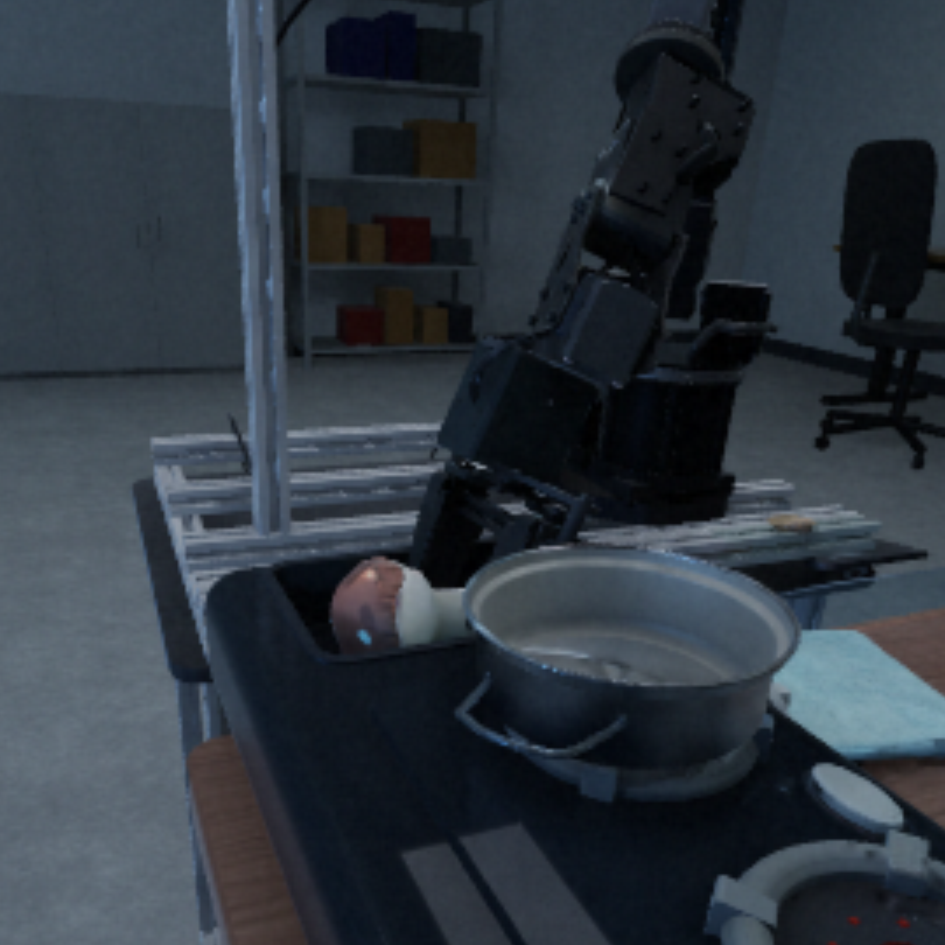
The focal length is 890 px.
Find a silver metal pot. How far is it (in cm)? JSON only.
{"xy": [656, 670], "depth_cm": 29.6}
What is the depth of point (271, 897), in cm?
27.8
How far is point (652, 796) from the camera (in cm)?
25.1
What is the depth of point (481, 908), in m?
0.22
